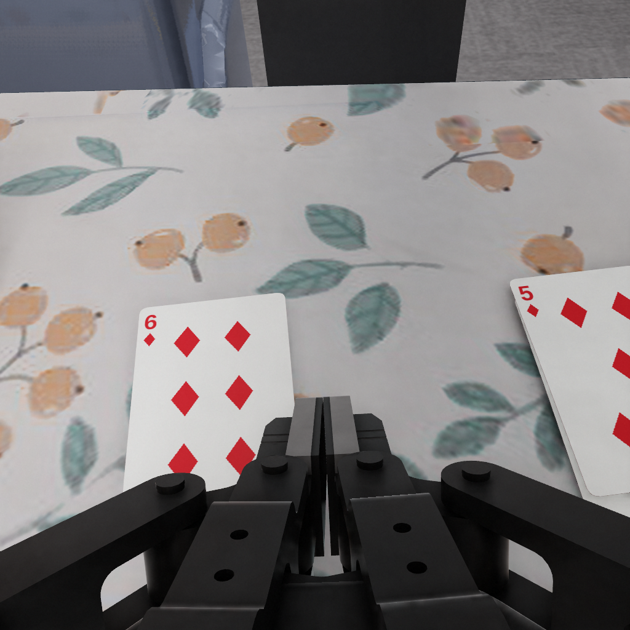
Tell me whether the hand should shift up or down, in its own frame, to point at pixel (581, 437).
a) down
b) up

a

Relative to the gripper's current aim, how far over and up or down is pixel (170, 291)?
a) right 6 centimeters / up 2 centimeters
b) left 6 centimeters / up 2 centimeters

b

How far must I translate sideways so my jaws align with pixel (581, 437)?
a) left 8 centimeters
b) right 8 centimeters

b

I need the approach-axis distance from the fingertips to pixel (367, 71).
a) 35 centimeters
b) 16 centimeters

a

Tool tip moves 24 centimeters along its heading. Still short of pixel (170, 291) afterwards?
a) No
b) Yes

a

